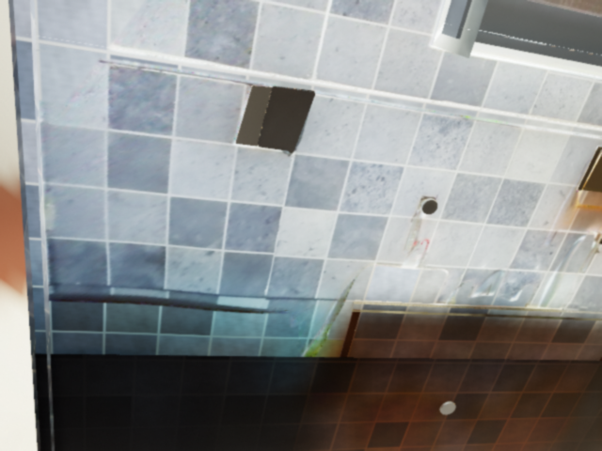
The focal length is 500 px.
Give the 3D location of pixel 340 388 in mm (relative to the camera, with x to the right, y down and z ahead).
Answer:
(97, 407, 1254)

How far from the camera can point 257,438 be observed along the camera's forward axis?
4.207 feet

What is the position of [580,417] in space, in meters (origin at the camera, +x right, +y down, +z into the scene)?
(0.839, 0.577, 1.509)

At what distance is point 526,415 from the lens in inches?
57.20

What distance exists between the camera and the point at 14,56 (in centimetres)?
76.1

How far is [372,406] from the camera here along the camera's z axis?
130.8 cm

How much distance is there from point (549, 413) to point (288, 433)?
780 mm

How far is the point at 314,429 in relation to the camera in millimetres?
1309

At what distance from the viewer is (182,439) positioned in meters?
1.233

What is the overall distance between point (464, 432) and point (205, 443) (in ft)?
2.389

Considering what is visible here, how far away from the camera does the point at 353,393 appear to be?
1.271 m

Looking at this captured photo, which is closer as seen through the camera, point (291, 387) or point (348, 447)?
point (291, 387)

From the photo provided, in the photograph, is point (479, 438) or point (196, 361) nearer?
point (196, 361)

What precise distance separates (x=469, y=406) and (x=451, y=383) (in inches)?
4.72

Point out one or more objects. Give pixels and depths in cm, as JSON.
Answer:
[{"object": "dark brown block", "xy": [288, 113], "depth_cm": 89.0}]

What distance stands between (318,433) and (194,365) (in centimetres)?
41.2

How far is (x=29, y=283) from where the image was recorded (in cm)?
95.0

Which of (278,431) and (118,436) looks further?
(278,431)
